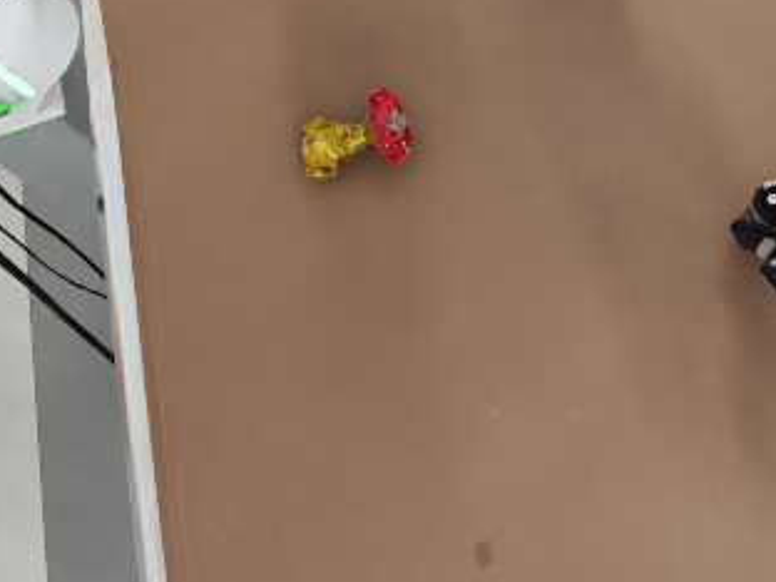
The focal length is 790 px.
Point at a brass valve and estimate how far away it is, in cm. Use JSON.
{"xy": [391, 130], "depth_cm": 53.0}
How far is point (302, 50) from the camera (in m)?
0.60
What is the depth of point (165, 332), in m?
0.56
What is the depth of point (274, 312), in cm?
55.0
